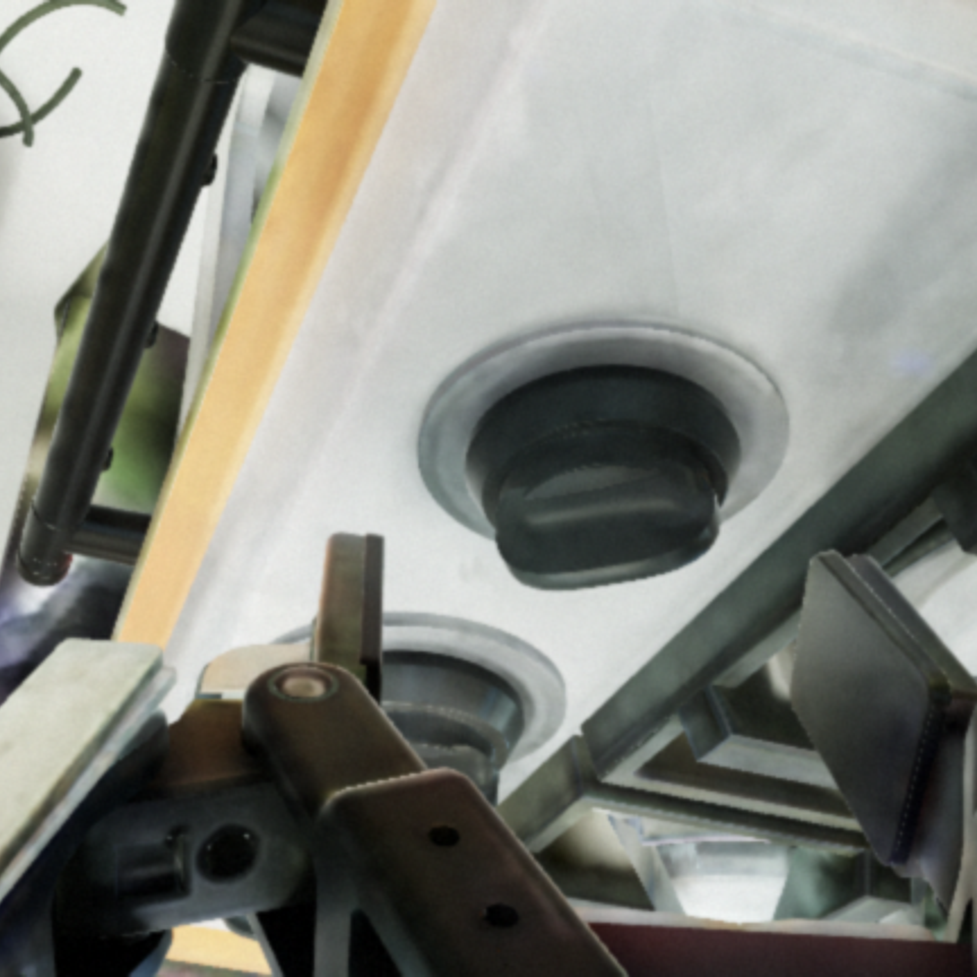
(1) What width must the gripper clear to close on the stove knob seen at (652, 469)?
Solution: About 3.5cm.
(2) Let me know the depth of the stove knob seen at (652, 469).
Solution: About 16.1cm.
